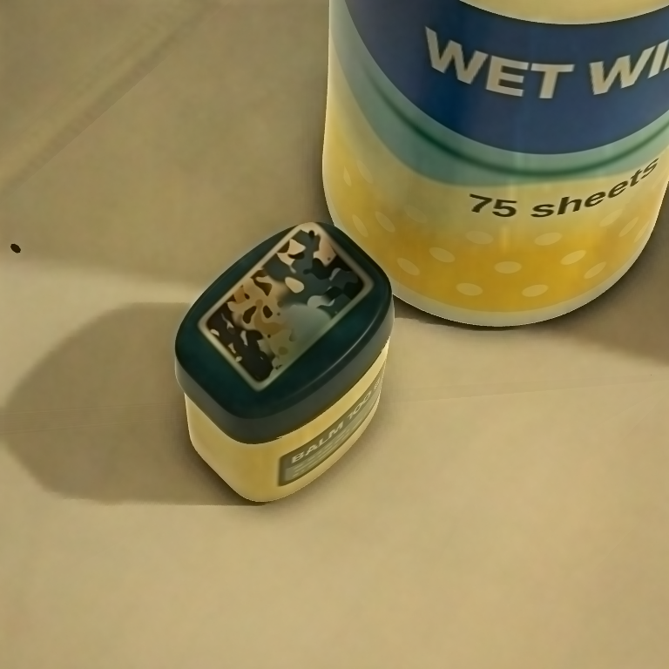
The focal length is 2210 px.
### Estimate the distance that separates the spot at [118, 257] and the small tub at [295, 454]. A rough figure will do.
approx. 11 cm

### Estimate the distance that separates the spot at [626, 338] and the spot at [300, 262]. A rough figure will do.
approx. 13 cm

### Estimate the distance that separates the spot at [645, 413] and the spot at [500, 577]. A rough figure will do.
approx. 7 cm

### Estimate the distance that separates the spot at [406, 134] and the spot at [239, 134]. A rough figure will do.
approx. 13 cm

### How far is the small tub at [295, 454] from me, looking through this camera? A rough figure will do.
approx. 62 cm

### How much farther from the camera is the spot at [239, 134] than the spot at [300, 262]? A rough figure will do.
approx. 10 cm

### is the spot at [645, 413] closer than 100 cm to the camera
yes

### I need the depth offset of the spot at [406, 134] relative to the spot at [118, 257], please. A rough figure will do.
approx. -10 cm

